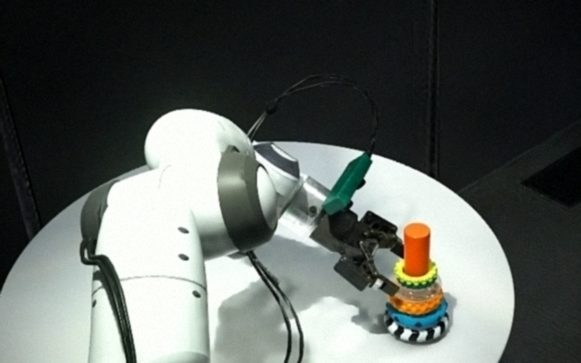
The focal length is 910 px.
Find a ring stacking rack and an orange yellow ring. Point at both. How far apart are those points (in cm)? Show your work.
Ring stacking rack: at (413, 231), depth ≈ 140.6 cm
Orange yellow ring: at (430, 307), depth ≈ 144.5 cm
Offset in the image plane ≈ 12.6 cm
Depth offset = 144.5 - 140.6 = 3.9 cm
Straight-line distance = sqrt(offset in the image plane^2 + depth offset^2) = sqrt(12.6^2 + 3.9^2) = 13.2 cm
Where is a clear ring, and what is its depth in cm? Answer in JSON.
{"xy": [422, 297], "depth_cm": 143.3}
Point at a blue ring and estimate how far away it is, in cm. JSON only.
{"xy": [414, 322], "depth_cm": 145.3}
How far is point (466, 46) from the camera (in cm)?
327.1
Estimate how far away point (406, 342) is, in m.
1.480
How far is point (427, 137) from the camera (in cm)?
336.2
